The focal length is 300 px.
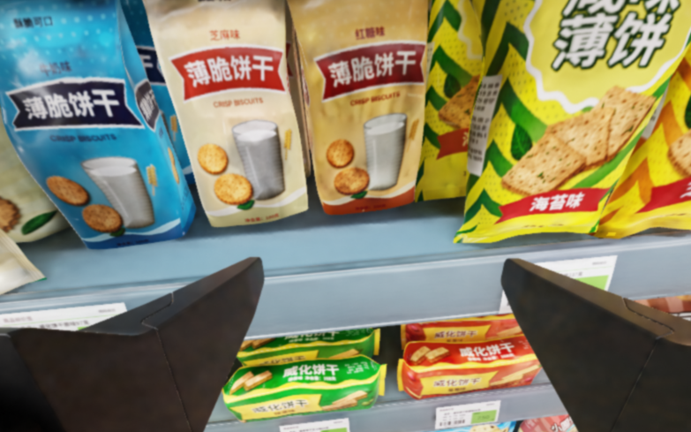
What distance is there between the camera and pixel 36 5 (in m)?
0.18

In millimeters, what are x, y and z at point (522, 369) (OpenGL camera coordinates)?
(210, -184, -345)

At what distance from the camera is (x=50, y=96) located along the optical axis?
194 mm

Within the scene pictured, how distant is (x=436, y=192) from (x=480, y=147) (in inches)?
2.95

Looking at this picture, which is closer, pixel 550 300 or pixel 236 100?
pixel 550 300

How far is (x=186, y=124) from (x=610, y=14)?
0.24m

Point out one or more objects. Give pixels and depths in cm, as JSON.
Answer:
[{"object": "green wafer pack", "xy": [350, 385], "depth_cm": 32.0}]

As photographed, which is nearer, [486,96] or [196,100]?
[486,96]

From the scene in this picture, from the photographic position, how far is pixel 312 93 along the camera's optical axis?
0.678ft

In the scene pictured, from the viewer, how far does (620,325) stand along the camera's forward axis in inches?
2.41

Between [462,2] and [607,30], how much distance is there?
0.08m

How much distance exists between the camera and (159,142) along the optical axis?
0.22m

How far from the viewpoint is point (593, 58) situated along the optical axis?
5.95 inches

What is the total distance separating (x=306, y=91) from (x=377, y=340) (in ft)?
1.01

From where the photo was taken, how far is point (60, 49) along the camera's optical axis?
18.6 cm

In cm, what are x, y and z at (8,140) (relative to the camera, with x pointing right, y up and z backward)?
(-23.4, 5.1, -21.6)

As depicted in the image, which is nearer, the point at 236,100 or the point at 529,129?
the point at 529,129

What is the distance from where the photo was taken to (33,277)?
207mm
